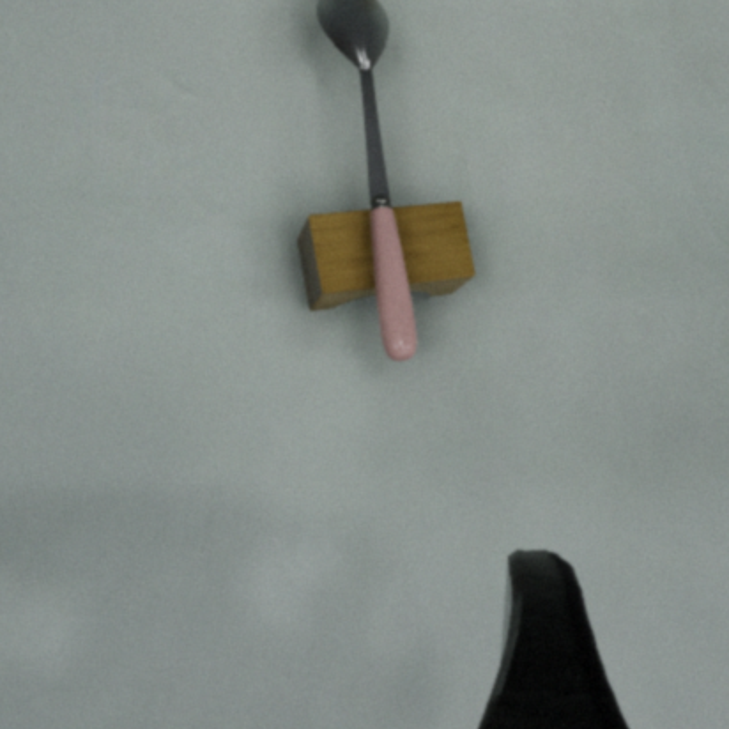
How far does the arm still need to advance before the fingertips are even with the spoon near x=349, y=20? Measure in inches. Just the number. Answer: 10.5
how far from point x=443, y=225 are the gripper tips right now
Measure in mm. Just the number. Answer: 246
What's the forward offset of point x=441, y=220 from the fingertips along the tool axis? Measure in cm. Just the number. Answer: 24.6
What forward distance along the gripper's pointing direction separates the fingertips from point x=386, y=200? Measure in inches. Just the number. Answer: 9.4
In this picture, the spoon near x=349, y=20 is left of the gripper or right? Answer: left
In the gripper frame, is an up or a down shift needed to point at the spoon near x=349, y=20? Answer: up
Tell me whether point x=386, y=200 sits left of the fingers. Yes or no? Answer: yes
